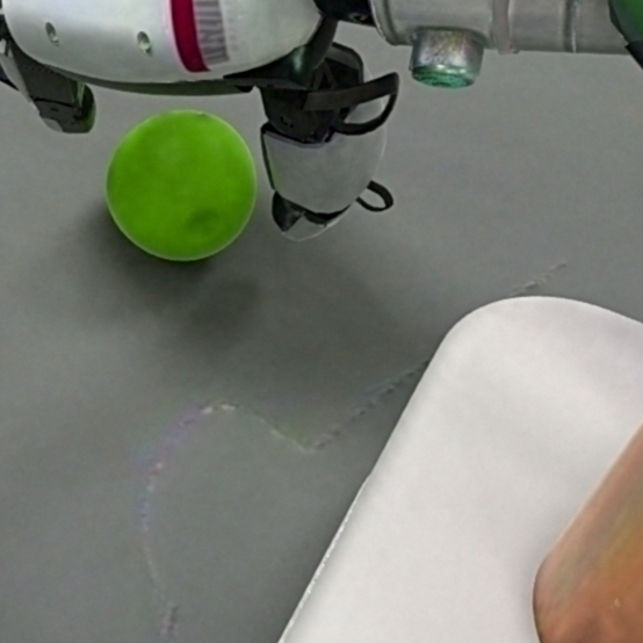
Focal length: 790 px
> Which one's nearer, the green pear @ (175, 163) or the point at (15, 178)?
green pear @ (175, 163)
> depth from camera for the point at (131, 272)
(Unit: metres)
0.330
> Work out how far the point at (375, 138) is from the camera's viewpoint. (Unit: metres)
0.254
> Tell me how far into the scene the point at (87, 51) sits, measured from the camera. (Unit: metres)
0.198
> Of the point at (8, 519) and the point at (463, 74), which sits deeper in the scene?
point at (8, 519)
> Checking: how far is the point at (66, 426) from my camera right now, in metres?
0.272
